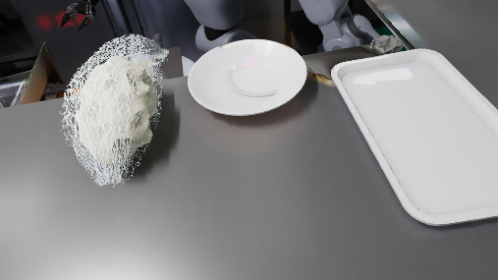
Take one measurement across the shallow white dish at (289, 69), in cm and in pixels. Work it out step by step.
Physical span ≈ 19.4 cm
Edge pixels: (188, 77), (306, 77)
Apparent span = 306 - 188 = 118 px
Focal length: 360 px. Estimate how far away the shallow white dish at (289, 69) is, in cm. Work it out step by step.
Depth = focal length * physical span / apparent span = 360 * 19.4 / 118 = 59.2 cm
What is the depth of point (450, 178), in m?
0.437
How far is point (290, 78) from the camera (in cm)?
59.3
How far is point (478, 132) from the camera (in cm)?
47.9
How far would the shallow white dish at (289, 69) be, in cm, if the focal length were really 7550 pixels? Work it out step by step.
Depth = focal length * physical span / apparent span = 7550 * 19.4 / 118 = 1241.3 cm
